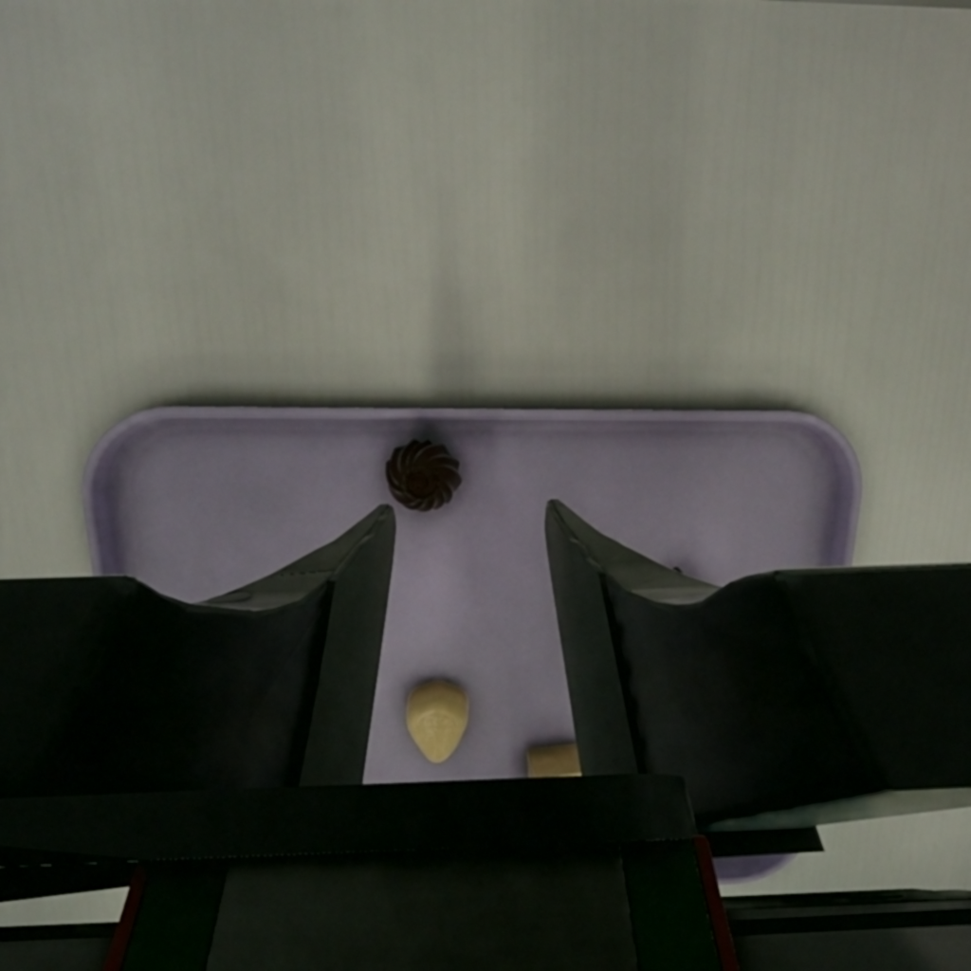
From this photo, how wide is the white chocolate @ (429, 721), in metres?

0.025 metres

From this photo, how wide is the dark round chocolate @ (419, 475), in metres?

0.029 metres

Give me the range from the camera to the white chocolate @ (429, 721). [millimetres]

205 millimetres

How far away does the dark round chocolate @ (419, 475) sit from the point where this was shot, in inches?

7.2 inches

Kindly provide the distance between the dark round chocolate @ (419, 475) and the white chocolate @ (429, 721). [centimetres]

10.3 centimetres

